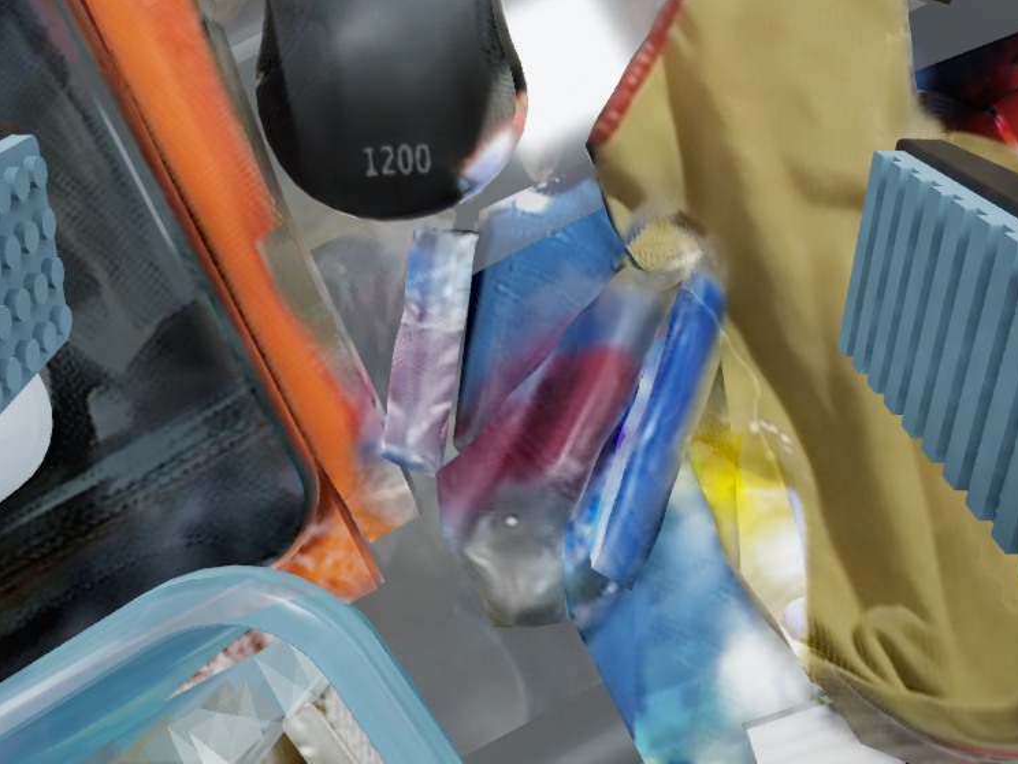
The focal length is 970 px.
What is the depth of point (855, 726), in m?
0.233
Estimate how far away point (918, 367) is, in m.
0.087
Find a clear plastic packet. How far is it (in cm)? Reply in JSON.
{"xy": [602, 349], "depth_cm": 22.5}
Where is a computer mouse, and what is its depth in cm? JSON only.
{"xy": [355, 108], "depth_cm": 23.7}
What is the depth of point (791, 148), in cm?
20.0
